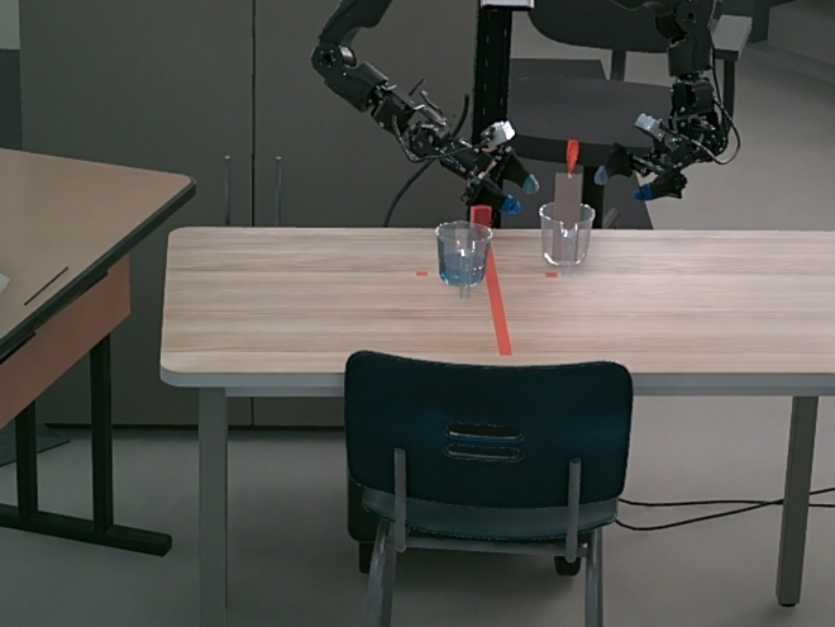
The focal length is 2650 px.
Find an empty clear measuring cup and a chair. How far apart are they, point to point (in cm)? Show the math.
Empty clear measuring cup: pixel (554, 234), depth ≈ 446.1 cm
Chair: pixel (566, 469), depth ≈ 410.7 cm
Gap across the image ≈ 36.6 cm
Depth gap = 446.1 - 410.7 = 35.4 cm
Distance = √(gap across the image² + depth gap²) = √(36.6² + 35.4²) = 50.9 cm
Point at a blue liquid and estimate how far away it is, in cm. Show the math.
Pixel: (459, 250)
Opposite edges: (438, 255), (486, 264)
Span in pixels = √((486 - 438)² + (264 - 255)²) = 49 px
Real span ≈ 8.2 cm
Distance from the camera = focal length · real span / span in pixels = 2650 · 8.2 / 49 = 443.5 cm
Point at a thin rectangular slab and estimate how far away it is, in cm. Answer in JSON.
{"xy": [566, 186], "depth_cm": 452.1}
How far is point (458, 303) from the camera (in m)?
4.330
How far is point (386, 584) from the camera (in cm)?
463.4
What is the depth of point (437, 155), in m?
4.487
